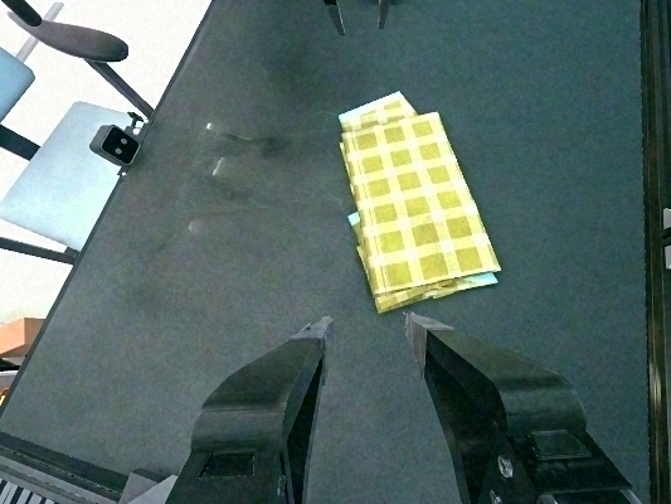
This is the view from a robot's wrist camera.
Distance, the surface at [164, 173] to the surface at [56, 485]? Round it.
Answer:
The estimated distance from the surface at [56, 485] to the surface at [164, 173] is 0.40m.
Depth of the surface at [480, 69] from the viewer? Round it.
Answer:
The distance between the camera and the surface at [480, 69] comes out to 0.42m.
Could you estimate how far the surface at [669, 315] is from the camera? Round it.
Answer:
The distance from the camera to the surface at [669, 315] is 0.27m.
